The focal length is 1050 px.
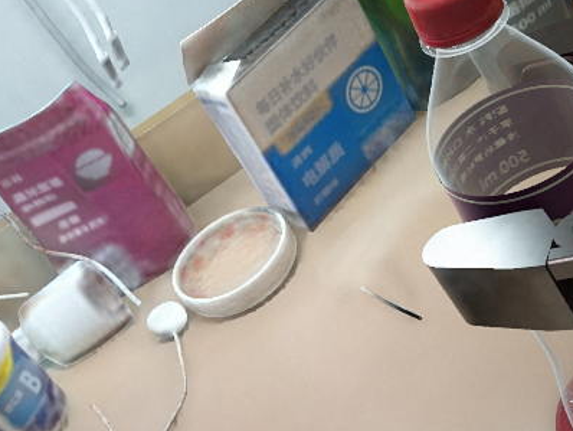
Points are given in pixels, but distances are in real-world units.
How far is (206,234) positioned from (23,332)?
0.508 feet

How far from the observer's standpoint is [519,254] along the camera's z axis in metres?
0.355

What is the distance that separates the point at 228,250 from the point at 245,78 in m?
0.143

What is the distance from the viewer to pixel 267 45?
0.701m

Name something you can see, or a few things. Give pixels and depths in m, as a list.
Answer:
- small dish (241,255): 0.756 m
- purple box (79,160): 0.742 m

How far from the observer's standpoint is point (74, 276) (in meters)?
0.763

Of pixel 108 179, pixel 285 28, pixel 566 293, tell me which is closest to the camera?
pixel 566 293

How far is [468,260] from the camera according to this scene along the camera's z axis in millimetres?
367

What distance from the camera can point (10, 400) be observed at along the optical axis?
69.2 cm

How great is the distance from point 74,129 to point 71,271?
10.8 cm

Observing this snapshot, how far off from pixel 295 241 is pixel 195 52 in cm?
15.4

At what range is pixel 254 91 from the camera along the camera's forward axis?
69.4 cm

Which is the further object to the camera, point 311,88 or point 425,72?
point 425,72

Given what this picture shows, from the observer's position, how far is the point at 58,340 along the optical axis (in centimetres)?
76.4

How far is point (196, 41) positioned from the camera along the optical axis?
684 mm

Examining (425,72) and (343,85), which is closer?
(343,85)

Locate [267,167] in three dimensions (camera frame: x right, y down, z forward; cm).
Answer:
(-1.3, -3.3, 72.0)

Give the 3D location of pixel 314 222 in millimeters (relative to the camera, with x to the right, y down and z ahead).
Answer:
(20, 5, 750)
